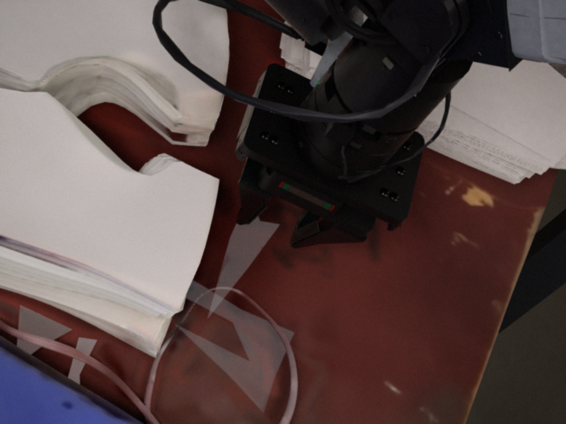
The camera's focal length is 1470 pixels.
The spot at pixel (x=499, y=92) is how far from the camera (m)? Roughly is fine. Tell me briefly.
The depth is 0.99 metres.
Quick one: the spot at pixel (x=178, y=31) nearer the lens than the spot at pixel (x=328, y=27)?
no
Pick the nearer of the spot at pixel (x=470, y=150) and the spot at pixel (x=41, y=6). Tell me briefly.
The closer one is the spot at pixel (x=41, y=6).
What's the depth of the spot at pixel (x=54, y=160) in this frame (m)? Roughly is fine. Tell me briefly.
0.80 metres.
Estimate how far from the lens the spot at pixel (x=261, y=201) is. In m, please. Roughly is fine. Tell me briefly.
I'd say 0.83 metres.
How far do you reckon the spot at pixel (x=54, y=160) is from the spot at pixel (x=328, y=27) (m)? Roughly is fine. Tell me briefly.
About 0.17 metres apart.
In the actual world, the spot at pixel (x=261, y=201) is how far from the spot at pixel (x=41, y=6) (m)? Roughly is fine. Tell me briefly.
Around 0.17 metres, point to point.
